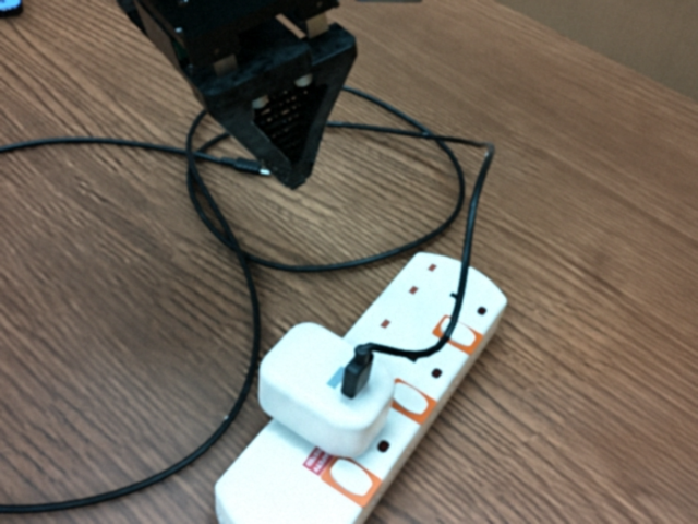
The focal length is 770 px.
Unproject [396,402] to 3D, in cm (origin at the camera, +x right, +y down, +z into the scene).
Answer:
(2.4, 7.0, 38.3)

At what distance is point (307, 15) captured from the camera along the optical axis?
0.299 meters

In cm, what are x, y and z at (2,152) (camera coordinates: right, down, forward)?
(-23.4, -7.4, 51.9)

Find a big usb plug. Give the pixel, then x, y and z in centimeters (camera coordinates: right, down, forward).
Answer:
[362, 371], at (0.6, 4.7, 33.3)

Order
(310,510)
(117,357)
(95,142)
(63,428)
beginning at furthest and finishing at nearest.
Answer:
(95,142) > (117,357) > (63,428) > (310,510)

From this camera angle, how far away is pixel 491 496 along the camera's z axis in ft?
1.274

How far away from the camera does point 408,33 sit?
2.255 ft

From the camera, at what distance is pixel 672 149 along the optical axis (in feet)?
2.003

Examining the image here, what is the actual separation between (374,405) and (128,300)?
0.584 ft

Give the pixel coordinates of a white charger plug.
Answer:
(307, 388)

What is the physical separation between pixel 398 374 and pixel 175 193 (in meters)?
0.211

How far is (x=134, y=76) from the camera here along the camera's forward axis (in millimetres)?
598

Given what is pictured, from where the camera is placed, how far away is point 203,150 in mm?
540

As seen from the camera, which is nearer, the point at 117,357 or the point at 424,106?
the point at 117,357

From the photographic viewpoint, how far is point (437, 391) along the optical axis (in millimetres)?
393

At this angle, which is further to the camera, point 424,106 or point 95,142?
point 424,106

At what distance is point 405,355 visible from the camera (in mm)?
343

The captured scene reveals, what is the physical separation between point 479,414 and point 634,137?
0.310 metres

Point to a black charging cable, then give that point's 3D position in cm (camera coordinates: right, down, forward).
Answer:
(62, 507), at (-13.2, 11.3, 35.6)

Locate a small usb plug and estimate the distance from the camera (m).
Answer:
[252,169], 0.530 m

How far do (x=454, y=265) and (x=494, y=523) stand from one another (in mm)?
148
